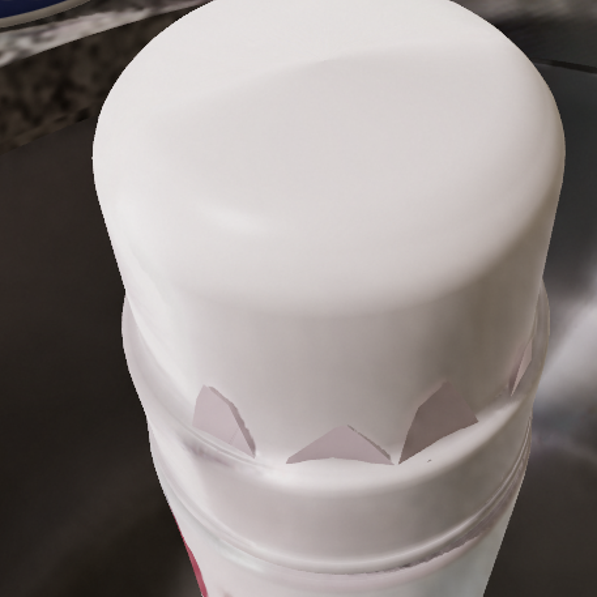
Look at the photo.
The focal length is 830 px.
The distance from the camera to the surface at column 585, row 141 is 22.2 centimetres.
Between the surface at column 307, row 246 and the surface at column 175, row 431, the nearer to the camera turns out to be the surface at column 307, row 246.
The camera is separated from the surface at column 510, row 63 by 9.8 centimetres.
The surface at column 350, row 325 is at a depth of 8.6 centimetres.
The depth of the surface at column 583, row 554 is 25.6 centimetres.
